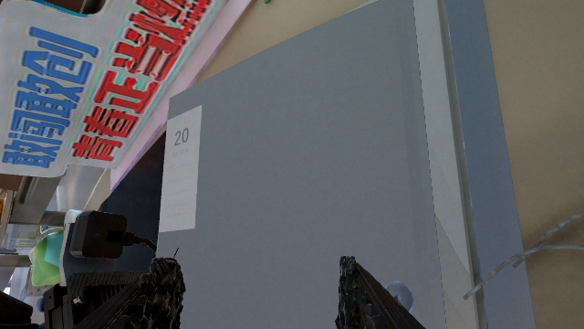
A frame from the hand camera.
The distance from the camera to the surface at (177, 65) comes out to 486 mm.
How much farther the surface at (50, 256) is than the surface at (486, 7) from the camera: 687 mm.
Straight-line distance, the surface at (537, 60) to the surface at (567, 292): 98 mm.
